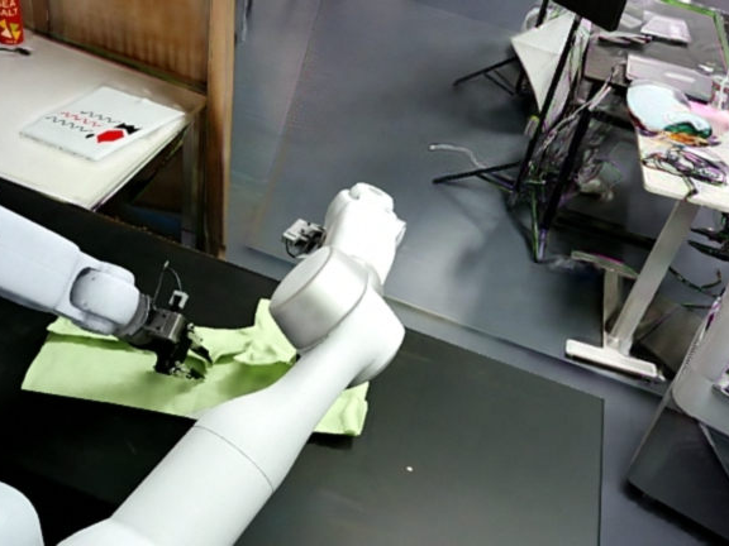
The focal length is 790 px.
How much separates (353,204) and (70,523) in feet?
2.385

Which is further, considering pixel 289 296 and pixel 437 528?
pixel 437 528

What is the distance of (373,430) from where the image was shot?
137.6 cm

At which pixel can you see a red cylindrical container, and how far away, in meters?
(13,25), 2.164 meters

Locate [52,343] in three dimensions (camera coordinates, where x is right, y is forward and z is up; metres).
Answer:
(-0.542, 1.388, -0.122)

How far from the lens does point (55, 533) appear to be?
51.40 inches

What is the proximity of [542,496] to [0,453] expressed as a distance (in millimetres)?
872

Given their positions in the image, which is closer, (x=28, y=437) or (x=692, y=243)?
(x=28, y=437)

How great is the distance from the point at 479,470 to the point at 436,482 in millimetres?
83

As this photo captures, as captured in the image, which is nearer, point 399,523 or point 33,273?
point 33,273

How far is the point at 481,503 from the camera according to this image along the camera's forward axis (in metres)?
1.297

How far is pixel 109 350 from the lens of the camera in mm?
1395

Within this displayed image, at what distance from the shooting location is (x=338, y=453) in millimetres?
1328

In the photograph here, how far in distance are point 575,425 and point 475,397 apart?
0.192m

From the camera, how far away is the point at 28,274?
39.99 inches

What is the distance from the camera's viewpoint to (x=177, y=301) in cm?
116.6

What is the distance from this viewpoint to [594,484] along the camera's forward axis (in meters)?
1.362

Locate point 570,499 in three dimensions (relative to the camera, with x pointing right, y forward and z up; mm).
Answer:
(349, 1330, -386)
